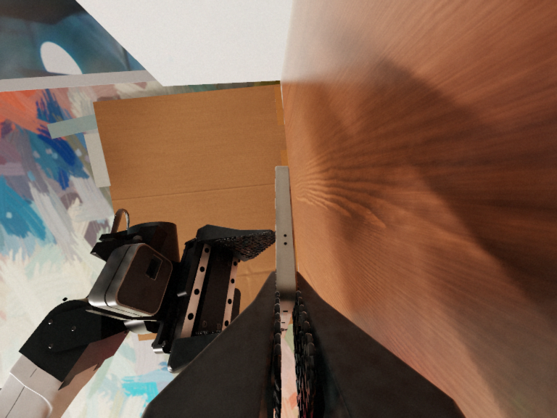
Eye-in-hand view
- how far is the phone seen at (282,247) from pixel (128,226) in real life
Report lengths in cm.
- 31.5cm or so.
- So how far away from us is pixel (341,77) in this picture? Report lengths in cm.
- The camera is 19.8cm from pixel (341,77).
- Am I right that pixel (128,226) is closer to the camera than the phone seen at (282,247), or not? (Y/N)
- N
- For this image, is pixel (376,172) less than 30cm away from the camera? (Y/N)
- Y
